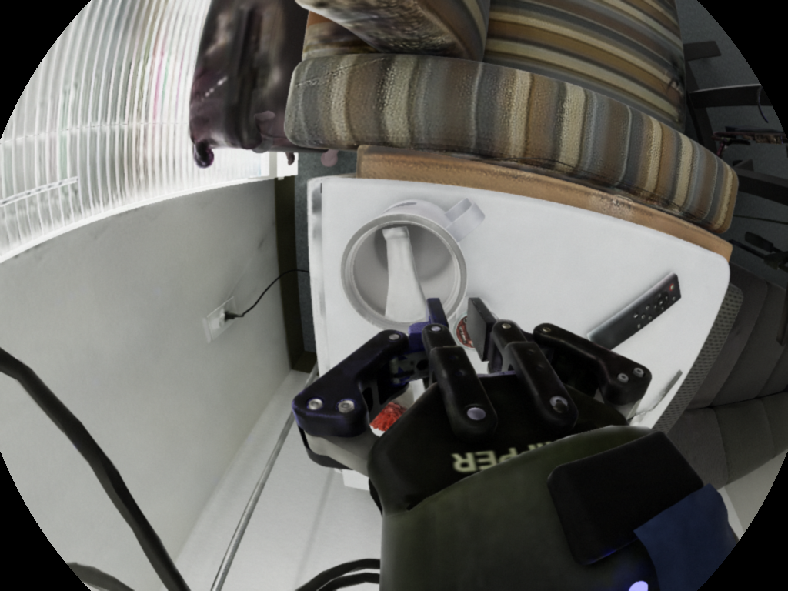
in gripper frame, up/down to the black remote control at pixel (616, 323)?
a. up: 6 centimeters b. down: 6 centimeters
b.
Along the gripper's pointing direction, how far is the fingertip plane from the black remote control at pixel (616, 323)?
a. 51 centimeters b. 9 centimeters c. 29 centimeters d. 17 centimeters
b.
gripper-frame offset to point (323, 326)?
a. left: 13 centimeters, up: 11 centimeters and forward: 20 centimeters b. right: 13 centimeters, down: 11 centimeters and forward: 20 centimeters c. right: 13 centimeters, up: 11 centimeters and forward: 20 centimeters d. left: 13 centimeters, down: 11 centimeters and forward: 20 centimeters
d.
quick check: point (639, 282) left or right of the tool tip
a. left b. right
b.
